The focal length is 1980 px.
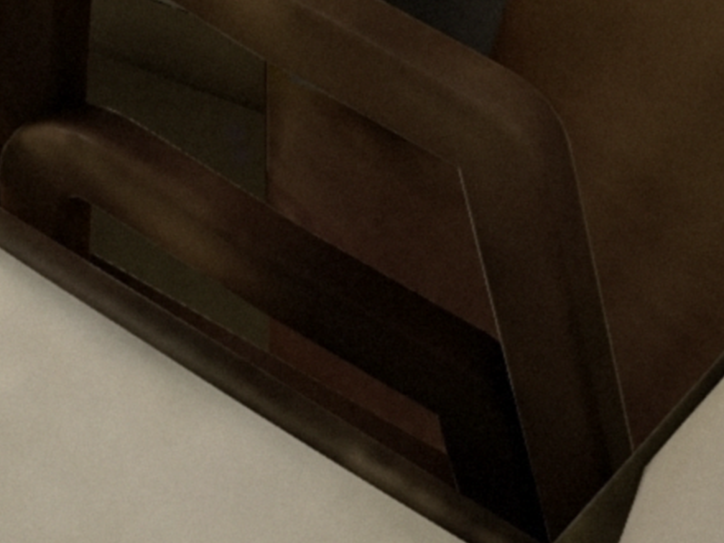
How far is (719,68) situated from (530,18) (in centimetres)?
8.9

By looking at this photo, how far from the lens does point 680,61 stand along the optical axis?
0.887 metres

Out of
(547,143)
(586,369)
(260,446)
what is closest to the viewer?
(547,143)

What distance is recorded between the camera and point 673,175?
0.932 meters

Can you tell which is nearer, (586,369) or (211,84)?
(586,369)

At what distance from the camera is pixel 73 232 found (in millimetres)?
940

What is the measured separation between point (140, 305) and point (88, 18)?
0.433 feet

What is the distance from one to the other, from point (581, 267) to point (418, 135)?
0.083 meters

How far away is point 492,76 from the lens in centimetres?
74.7

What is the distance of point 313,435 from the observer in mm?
873

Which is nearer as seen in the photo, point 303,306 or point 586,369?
point 586,369

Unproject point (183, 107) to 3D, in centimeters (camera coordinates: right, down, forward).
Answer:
(-17.0, -15.6, 188.6)

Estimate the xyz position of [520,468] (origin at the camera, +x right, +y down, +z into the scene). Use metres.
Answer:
(0.068, 0.084, 0.856)

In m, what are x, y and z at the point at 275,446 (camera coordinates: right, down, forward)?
(-0.038, 0.076, 0.866)

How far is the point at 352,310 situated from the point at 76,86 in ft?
0.553

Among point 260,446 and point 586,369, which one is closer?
point 586,369

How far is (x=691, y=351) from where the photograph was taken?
1.005 metres

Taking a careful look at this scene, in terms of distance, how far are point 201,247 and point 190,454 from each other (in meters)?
0.092

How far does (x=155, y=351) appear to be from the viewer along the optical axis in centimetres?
88.9

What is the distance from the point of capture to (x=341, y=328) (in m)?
0.862

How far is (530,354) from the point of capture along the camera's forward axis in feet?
2.647

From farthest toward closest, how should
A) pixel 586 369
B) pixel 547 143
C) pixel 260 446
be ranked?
pixel 260 446, pixel 586 369, pixel 547 143

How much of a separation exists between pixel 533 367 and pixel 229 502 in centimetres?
14.6
